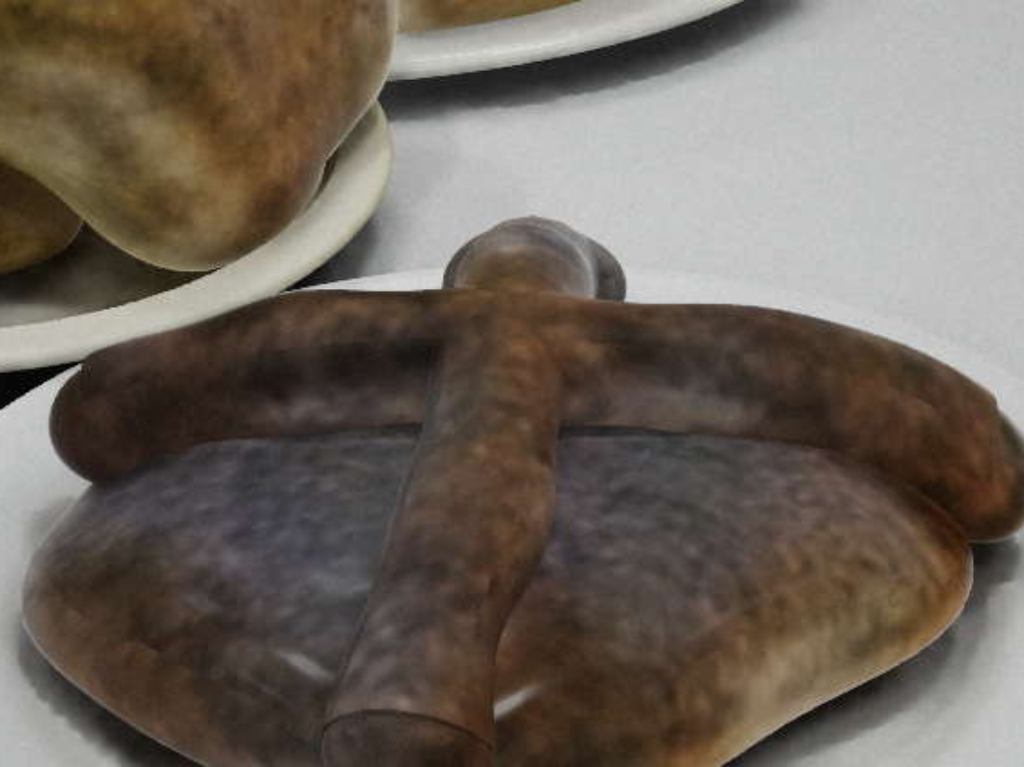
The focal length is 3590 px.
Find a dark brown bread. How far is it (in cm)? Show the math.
Pixel: (308, 624)
Edge pixels: (65, 676), (983, 386)
Size in pixels = √((983 - 65)² + (676 - 386)²) = 963 px
Actual size ≈ 13.6 cm
Distance = focal length × actual size / size in pixels = 3590 × 13.6 / 963 = 50.7 cm
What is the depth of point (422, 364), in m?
0.50
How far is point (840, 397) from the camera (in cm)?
50.3
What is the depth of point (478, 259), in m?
0.52
